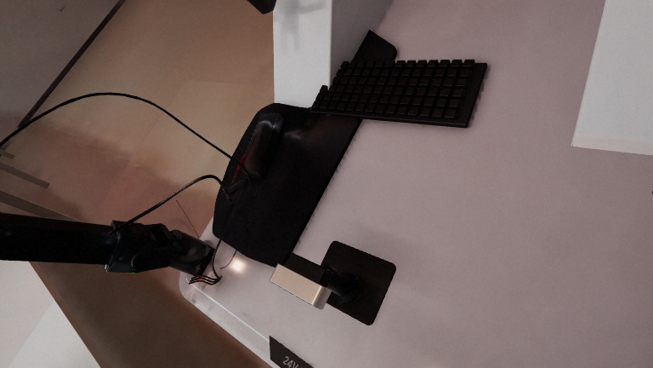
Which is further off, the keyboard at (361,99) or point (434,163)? Of the keyboard at (361,99) and point (434,163), the one sitting further away is the keyboard at (361,99).
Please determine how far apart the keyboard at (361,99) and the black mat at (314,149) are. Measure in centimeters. A string stretched from the keyboard at (361,99) to the black mat at (314,149) would measure 11.9 centimeters.
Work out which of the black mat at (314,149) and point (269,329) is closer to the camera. Depth-wise, of the black mat at (314,149) and point (269,329), the nearer is point (269,329).
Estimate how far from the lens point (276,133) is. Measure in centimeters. Seen from the camera, point (276,133) lies at a depth of 69.1 centimeters.
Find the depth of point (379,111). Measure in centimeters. Point (379,111) sits 58.7 centimeters from the camera.
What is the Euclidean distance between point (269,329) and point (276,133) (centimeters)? The distance from point (269,329) to point (276,133) is 35.0 centimeters.
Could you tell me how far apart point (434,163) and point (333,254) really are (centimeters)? The distance of point (434,163) from point (333,254) is about 19.6 centimeters.
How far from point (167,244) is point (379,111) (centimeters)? Point (379,111) and point (167,244) sit about 41.3 centimeters from each other.
